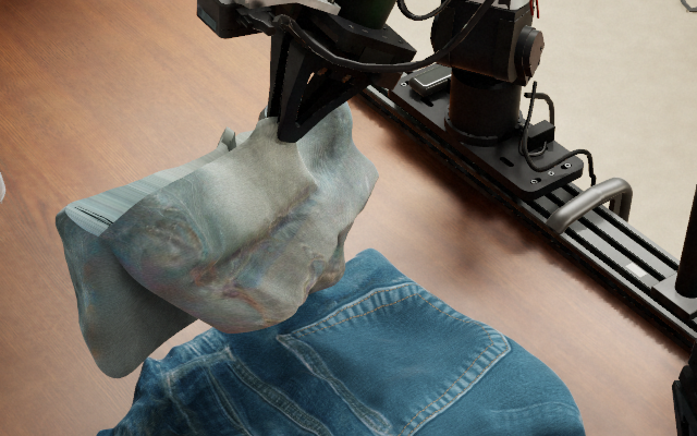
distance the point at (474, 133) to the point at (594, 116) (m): 1.43
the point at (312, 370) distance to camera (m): 1.15
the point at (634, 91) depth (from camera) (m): 2.81
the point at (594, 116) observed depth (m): 2.75
